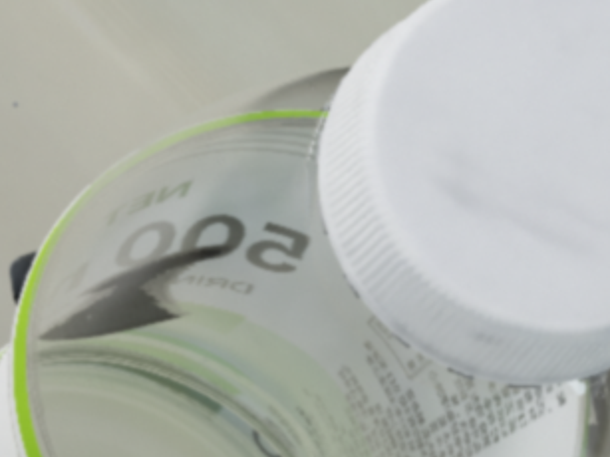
Depth reading at the bottle cap seen at (581,114)?
41.0 centimetres
What depth would a depth sensor at the camera report for point (114,153)?
68.7 centimetres
So how far is point (565,136) from point (24,100)?
28.3 centimetres
How far does point (24,100) lie from the point of view of this shot?
68.3 centimetres
how far away is point (591,203) from the bottle cap seen at (581,114)
0.9 centimetres
Which is nearer in depth, point (591,203) or point (20,90)?
point (591,203)
In terms of distance to the camera, which is greater: point (565,136) or point (72,128)?
point (72,128)
How far from point (72,128) is point (114,153)?
0.8 centimetres
